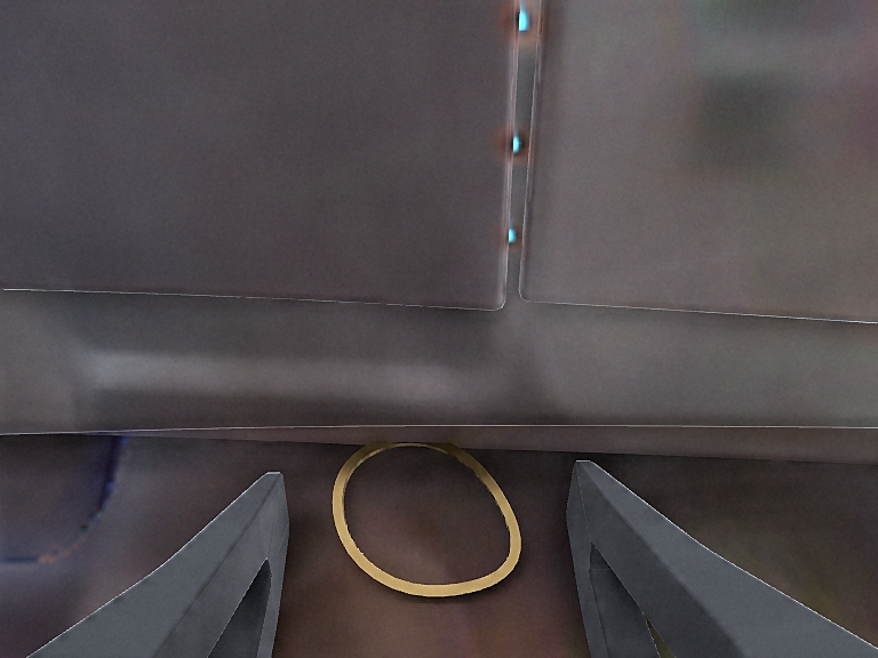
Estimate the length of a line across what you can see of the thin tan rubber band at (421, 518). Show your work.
Real span ≈ 3.3 cm
Edges: (333, 518), (515, 518)
Span in pixels = 515 - 333 = 182 px
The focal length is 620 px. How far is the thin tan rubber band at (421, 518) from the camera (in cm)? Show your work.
Depth = focal length * real span / span in pixels = 620 * 3.3 / 182 = 11.2 cm
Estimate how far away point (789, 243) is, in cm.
8.2
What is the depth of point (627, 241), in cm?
8.3
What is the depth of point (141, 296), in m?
0.096
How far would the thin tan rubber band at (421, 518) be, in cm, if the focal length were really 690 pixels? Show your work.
Depth = focal length * real span / span in pixels = 690 * 3.3 / 182 = 12.5 cm
